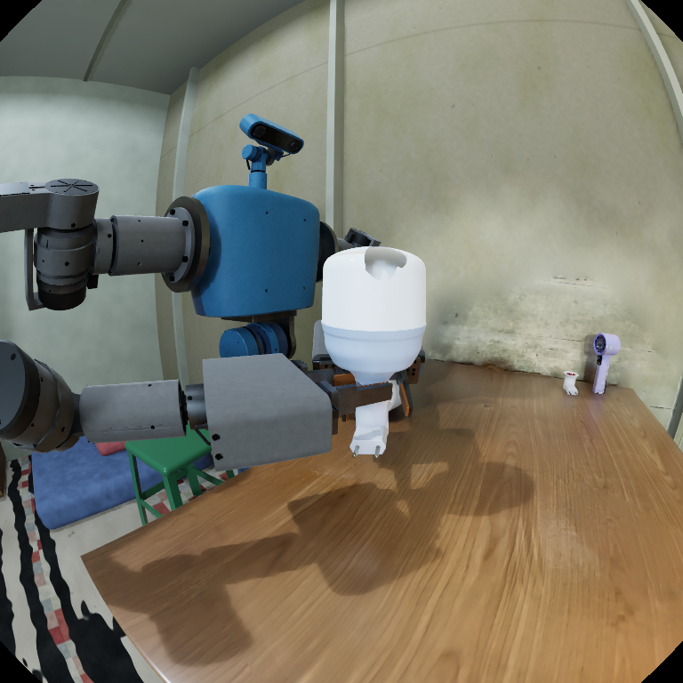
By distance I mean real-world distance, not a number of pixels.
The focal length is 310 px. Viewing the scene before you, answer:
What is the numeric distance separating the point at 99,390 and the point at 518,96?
119.1 centimetres

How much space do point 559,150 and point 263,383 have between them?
100.5cm

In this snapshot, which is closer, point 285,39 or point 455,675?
point 455,675

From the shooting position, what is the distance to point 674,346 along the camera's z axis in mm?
537

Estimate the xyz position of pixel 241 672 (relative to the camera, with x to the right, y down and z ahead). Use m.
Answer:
(-0.072, 0.239, 0.125)

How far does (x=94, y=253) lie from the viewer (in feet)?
1.074

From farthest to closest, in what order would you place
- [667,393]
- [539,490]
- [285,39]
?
[285,39] → [667,393] → [539,490]

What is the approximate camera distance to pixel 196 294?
0.531m

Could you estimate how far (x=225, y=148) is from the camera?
1393 millimetres

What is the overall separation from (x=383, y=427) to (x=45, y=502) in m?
1.591

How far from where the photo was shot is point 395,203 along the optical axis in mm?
968

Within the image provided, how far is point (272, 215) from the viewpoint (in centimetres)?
52.7

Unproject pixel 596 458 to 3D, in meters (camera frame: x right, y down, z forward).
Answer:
(0.416, 0.191, 0.367)

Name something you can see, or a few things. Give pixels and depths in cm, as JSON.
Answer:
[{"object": "lilac handheld fan", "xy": [603, 346], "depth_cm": 59.6}, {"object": "white led bulb", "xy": [384, 290], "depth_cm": 23.4}]

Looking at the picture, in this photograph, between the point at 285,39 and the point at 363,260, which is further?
the point at 285,39

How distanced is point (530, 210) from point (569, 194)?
13.8cm

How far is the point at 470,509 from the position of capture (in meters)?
0.315

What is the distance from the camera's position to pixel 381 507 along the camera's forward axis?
33.3 cm
